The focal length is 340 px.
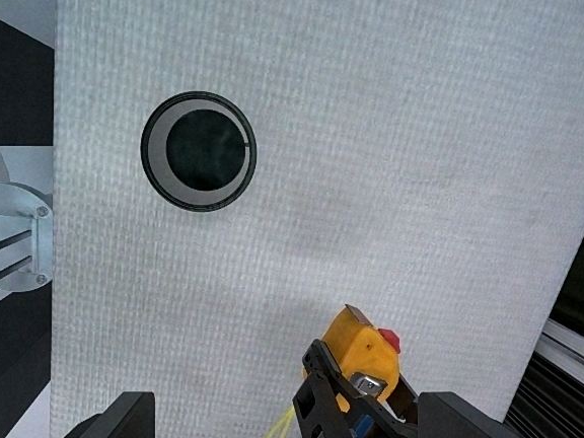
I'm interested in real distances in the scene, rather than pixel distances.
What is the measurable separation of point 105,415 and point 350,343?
197 millimetres

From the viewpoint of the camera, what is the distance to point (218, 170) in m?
0.346

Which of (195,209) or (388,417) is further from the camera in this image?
(195,209)

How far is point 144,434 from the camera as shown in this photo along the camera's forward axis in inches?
2.74

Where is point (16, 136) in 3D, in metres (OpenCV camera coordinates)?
(-0.368, -0.110, 0.417)

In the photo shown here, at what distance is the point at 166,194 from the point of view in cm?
25.2

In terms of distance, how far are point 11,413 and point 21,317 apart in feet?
0.595

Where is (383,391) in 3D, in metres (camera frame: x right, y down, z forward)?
(0.068, 0.133, 0.257)

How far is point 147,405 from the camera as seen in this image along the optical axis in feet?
0.237

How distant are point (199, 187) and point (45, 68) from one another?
1.092 feet

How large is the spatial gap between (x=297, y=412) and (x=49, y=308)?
0.716 meters

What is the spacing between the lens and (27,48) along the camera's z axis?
16.31 inches

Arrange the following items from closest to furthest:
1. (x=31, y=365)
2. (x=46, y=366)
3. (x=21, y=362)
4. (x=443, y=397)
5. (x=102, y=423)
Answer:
(x=102, y=423), (x=443, y=397), (x=21, y=362), (x=31, y=365), (x=46, y=366)

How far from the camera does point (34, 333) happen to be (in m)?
0.580

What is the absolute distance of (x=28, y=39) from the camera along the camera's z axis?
41.4 centimetres

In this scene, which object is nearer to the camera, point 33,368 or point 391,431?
point 391,431

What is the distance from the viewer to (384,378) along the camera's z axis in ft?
0.844
